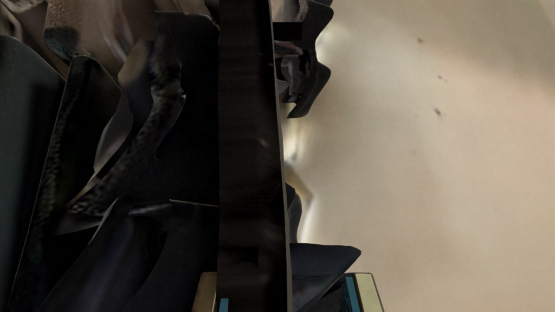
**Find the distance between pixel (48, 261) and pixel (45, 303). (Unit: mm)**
I'd say 33 mm.

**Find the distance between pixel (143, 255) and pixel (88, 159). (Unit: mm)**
I'd say 62 mm.

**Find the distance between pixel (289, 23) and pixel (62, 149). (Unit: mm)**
I'd say 140 mm.

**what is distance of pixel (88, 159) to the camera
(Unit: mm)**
Pixel (88, 159) sits about 177 mm away.

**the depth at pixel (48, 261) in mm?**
About 146 mm from the camera.

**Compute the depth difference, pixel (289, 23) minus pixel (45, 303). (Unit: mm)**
About 95 mm further away.

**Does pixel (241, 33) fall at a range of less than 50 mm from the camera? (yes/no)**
No.

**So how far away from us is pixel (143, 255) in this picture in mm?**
Pixel (143, 255) sits about 148 mm away.

